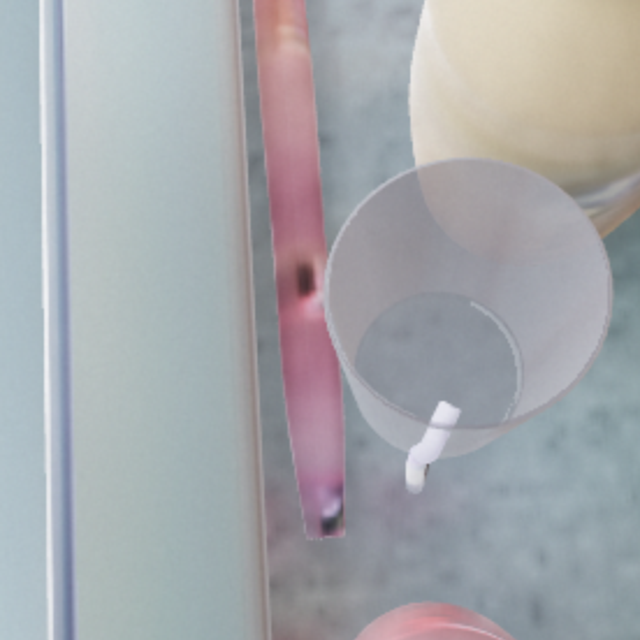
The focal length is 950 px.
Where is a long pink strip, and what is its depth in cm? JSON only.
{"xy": [274, 52], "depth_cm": 25.1}
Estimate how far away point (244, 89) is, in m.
0.266
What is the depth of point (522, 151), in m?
0.174
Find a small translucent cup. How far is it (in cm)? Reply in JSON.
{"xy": [513, 279], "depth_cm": 21.7}
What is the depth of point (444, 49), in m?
0.166
